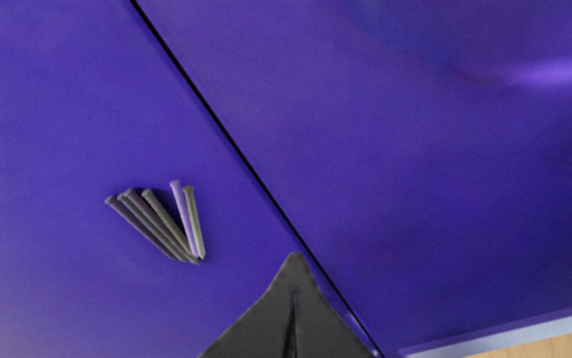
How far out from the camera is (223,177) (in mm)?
159

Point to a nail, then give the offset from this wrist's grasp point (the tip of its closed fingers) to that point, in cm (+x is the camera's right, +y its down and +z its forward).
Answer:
(188, 190), offset (-5.0, -2.6, 3.7)

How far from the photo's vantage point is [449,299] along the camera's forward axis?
8.13 inches

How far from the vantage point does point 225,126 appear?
0.472ft

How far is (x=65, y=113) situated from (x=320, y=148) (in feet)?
0.36

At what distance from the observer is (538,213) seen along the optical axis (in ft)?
0.55

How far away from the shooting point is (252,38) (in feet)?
0.41

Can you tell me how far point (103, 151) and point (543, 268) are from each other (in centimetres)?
24.3

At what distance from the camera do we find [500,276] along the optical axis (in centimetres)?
19.3

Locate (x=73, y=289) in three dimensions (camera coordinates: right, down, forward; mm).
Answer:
(-135, 70, 209)

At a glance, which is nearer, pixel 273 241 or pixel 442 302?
pixel 273 241

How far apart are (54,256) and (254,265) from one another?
0.12 metres

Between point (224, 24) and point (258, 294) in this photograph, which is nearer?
point (224, 24)

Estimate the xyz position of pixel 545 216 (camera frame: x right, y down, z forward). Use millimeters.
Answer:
(132, 19, 168)

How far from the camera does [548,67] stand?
0.13 m

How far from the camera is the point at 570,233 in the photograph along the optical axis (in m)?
0.17

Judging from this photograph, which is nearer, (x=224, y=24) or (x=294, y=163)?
(x=224, y=24)

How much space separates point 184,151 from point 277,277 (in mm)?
83
